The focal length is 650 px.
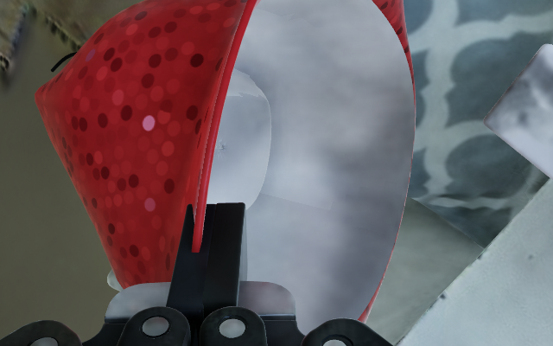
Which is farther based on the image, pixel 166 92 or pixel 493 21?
pixel 493 21

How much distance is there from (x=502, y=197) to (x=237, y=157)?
35.6cm

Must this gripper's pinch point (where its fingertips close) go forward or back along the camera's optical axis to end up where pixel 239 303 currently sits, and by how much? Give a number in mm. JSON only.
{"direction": "back", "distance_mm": 33}

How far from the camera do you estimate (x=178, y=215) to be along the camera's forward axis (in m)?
0.163

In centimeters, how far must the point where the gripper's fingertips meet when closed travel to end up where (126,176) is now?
3.7

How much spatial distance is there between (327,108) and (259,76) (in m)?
0.045

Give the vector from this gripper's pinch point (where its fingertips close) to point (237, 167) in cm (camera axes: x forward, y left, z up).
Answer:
(15.9, 0.5, 1.8)

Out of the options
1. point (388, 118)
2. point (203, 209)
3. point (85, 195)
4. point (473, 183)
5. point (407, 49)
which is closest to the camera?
point (203, 209)

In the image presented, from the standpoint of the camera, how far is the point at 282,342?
0.384ft

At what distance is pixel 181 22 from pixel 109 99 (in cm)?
3.1

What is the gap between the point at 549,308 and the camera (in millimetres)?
422

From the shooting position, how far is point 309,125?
358 millimetres

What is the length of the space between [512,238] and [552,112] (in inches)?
10.84

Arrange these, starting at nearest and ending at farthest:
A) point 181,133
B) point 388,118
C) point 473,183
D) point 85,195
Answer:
point 181,133 → point 85,195 → point 388,118 → point 473,183

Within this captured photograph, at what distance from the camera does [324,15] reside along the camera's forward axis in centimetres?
29.7

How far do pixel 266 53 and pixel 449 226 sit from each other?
1.369ft

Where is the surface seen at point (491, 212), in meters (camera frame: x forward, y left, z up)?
(0.608, -0.203, -0.037)

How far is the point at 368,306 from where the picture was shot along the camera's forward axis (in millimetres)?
331

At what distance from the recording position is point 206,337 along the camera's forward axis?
11.2 centimetres

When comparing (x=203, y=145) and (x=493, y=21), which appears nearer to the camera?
(x=203, y=145)

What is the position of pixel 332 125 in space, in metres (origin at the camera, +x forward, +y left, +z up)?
(0.360, -0.031, 0.026)

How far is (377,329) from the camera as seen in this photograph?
73.2cm

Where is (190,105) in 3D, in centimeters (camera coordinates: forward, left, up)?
(17.4, 2.3, 1.8)

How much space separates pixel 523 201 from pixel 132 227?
1.617 feet

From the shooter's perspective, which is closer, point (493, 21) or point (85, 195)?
point (85, 195)

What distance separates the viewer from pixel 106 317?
123 millimetres

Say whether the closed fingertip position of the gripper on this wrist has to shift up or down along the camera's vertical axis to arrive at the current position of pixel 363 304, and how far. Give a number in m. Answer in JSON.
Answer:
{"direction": "down", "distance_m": 0.052}
